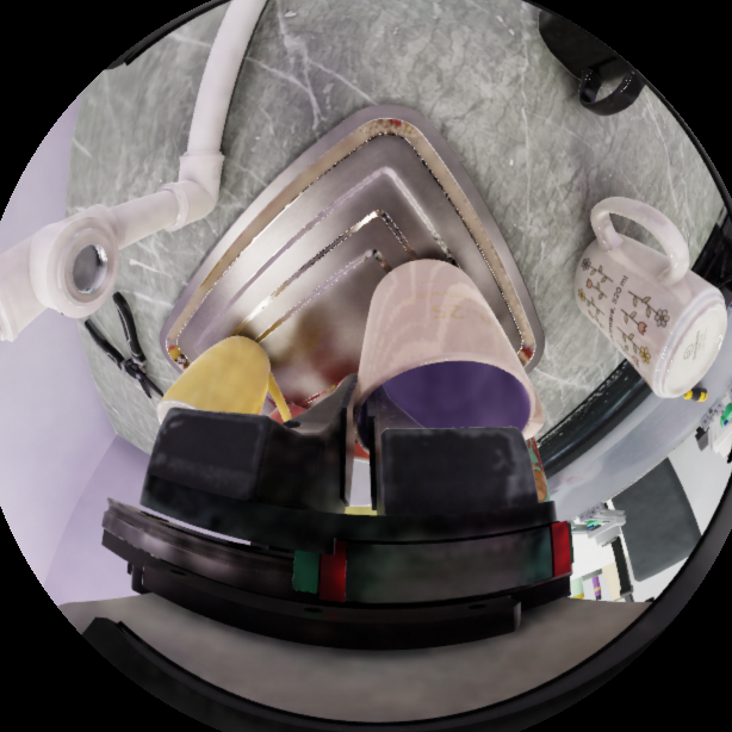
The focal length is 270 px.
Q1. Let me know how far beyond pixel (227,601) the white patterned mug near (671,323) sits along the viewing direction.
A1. 6.1 centimeters.

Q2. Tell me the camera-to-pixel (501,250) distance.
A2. 16.7 centimeters.

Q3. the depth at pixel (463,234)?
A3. 17.4 centimeters.

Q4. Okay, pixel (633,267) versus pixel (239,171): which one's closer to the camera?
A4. Pixel (633,267).

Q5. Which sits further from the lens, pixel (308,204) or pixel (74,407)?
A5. Pixel (74,407).

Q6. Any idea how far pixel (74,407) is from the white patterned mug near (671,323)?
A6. 76.3 centimeters.

